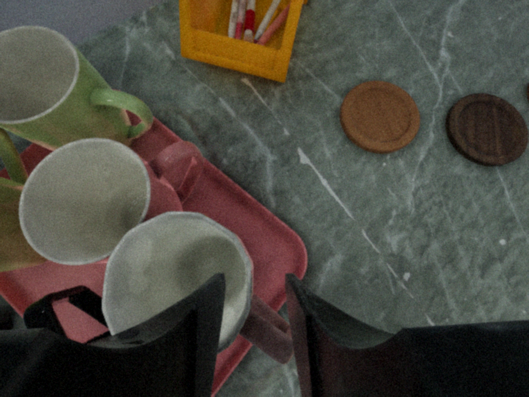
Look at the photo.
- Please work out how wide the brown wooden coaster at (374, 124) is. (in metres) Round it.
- About 0.09 metres.
